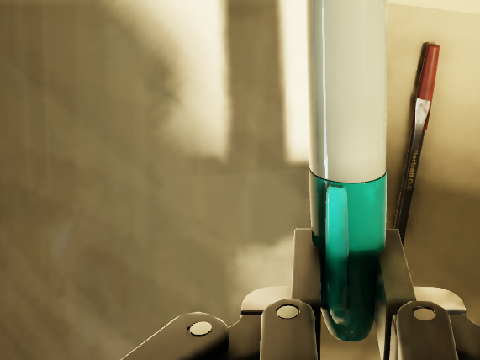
The distance from the fingertips to the pen is 266 mm.
